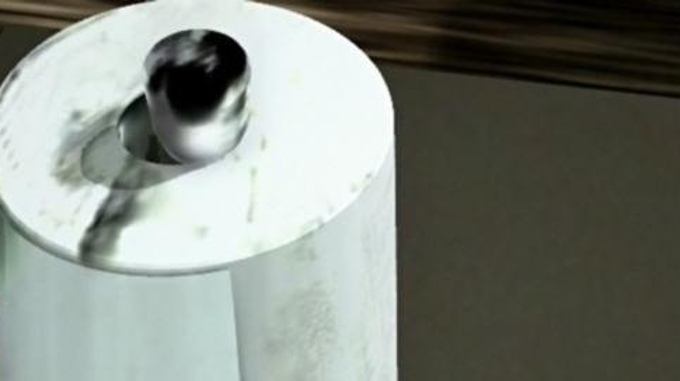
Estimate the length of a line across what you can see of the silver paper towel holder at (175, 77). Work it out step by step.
Physical size ≈ 4.3 cm
Edge pixels: (196, 29), (196, 162)
Size in pixels = 162 − 29 = 133 px
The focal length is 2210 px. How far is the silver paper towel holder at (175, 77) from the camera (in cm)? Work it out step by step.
Distance from the camera = focal length × physical size ÷ size in pixels = 2210 × 4.3 ÷ 133 = 71.5 cm
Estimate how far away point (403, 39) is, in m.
2.686
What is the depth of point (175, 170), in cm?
72.2
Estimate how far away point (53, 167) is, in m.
0.732
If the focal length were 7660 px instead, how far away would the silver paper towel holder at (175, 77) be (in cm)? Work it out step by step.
Distance from the camera = focal length × physical size ÷ size in pixels = 7660 × 4.3 ÷ 133 = 247.7 cm
